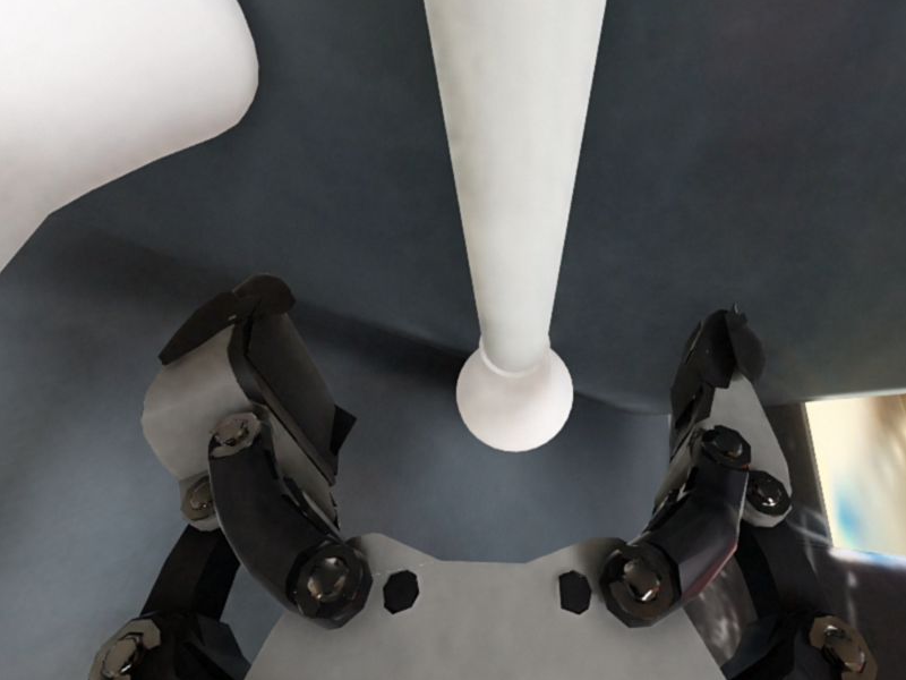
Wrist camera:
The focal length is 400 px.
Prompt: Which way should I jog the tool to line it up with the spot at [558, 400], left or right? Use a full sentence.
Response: In this image, the spot at [558, 400] sits on the gripper's right.

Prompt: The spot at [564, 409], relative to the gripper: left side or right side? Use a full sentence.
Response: In this image, the spot at [564, 409] sits on the gripper's right.

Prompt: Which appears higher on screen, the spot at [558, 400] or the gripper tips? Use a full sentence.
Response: In the 2D image, the gripper tips appear higher than the spot at [558, 400].

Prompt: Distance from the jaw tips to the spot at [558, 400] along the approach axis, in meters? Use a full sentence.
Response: The remaining forward travel before the fingers are even with the spot at [558, 400] is 0.019m.

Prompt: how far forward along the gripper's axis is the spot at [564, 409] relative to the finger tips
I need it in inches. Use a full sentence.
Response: Measured along the approach axis, the fingertips are short of the spot at [564, 409] by 0.8in.

